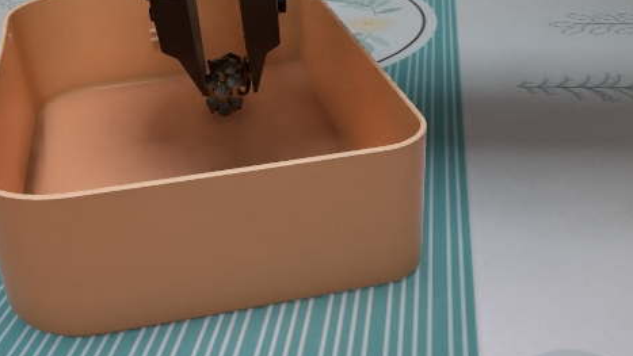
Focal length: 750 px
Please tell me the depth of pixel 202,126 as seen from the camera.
Around 316 millimeters.

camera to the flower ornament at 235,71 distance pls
Around 288 millimeters.

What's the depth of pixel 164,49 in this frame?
Around 267 millimeters.

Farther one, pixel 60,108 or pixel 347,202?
Pixel 60,108.

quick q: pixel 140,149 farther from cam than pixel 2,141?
Yes.

